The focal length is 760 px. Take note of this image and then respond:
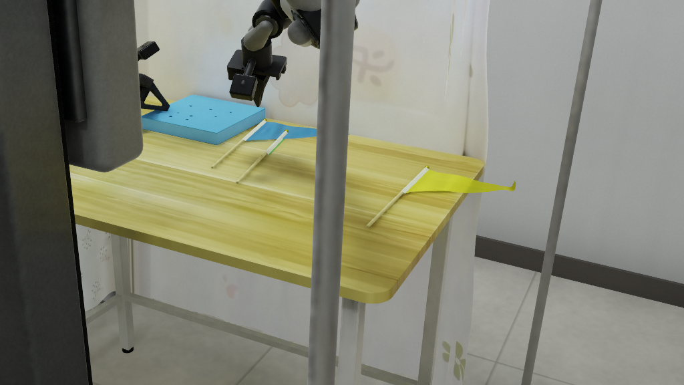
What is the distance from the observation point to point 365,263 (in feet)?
3.76

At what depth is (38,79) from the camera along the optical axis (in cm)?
91.4

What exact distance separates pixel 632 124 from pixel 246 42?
1.45 meters

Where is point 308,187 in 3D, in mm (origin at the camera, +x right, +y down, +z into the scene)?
(-61, -9, 1395)

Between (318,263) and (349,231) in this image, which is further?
(349,231)

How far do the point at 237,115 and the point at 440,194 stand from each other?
52.4 centimetres

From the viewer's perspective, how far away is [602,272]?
2554mm

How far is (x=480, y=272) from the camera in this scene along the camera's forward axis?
2.63 meters

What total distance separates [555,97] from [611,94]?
17.0 cm

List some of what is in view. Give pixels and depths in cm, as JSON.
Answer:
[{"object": "blue block", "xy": [199, 110], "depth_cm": 168.3}, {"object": "yellow flag", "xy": [432, 184], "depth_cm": 142.9}, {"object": "green flag", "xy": [280, 140], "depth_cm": 160.3}]

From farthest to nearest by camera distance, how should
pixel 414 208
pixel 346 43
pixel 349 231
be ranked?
pixel 414 208
pixel 349 231
pixel 346 43

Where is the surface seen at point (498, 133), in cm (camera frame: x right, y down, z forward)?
(52.7, -19.9, 254.4)

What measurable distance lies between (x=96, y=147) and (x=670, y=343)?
6.285 ft

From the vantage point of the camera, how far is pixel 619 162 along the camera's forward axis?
241.1 cm

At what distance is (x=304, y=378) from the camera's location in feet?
6.74

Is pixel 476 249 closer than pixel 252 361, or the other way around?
pixel 252 361

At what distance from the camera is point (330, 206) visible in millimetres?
559

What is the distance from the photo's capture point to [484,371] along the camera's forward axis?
2.12 meters
